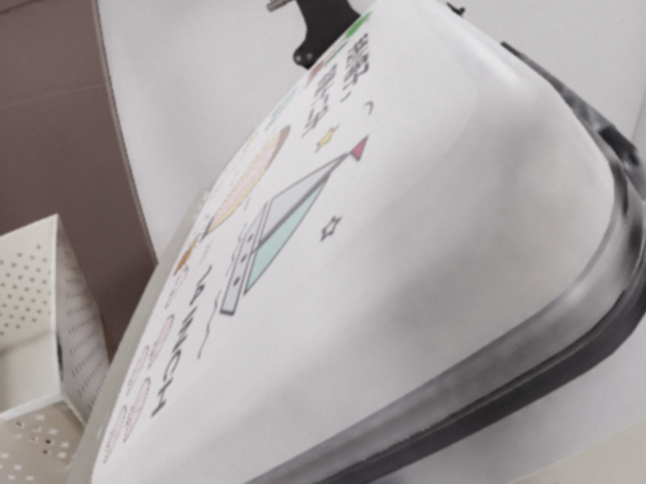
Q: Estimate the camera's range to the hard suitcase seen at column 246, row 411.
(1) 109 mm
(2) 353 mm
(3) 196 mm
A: 1
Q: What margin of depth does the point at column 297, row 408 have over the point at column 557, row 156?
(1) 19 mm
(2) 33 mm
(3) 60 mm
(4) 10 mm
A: 2
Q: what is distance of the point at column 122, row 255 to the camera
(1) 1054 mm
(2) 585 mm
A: 1
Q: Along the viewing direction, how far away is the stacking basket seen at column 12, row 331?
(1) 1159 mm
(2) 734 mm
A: 2
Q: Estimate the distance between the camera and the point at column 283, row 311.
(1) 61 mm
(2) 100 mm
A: 2
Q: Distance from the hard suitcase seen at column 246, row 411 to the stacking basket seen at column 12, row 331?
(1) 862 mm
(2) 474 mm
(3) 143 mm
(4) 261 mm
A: 1
